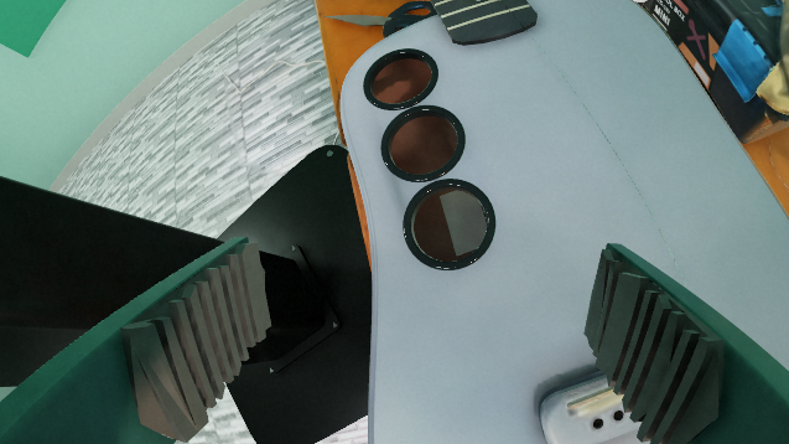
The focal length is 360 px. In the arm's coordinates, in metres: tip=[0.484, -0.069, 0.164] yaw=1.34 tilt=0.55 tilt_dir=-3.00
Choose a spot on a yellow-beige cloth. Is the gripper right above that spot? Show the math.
Yellow-beige cloth: pixel (769, 94)
Where the gripper would land: (469, 302)
Offset right in the picture ≈ 0.221 m
Offset up in the picture ≈ 0.136 m
Picture right, in the arm's axes = (cos(yaw), sin(yaw)) = (cos(1.34), sin(1.34)) = (0.229, 0.973)
Picture up, in the arm's axes = (-sin(yaw), cos(yaw)) = (-0.973, 0.229)
Move = offset right * picture right + offset up * picture up = 0.221 * (0.229, 0.973) + 0.136 * (-0.973, 0.229) = (-0.082, 0.246) m
Goal = tip + move = (0.484, -0.069) + (-0.082, 0.246) = (0.402, 0.177) m
Distance to move = sqrt((-0.082)^2 + 0.246^2) = 0.259 m
Lined up (within 0.02 m)? 0.259 >= 0.02, so no
